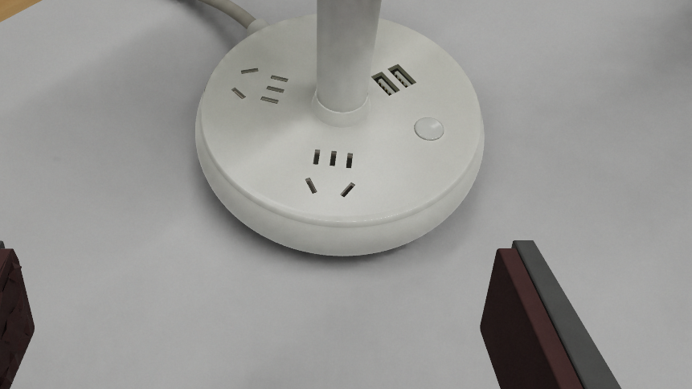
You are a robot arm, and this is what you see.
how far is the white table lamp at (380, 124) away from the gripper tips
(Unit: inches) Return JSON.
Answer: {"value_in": 6.4}
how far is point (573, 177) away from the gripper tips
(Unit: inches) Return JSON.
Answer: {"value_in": 8.5}
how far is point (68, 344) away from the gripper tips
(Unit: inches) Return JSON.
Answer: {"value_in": 6.0}
